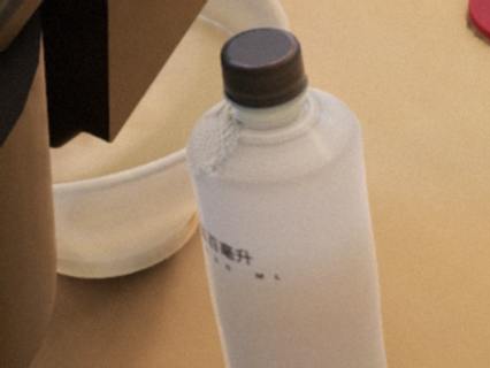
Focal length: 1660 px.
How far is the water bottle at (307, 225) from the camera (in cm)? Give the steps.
Real span ≈ 6.3 cm
Endpoints: (201, 238), (371, 218)
Span in pixels = √((371 − 201)² + (238 − 218)²) = 171 px
Distance = focal length × real span / span in pixels = 1660 × 6.3 / 171 = 61.2 cm
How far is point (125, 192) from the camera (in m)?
0.699
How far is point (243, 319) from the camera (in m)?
0.622
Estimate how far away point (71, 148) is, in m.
0.739
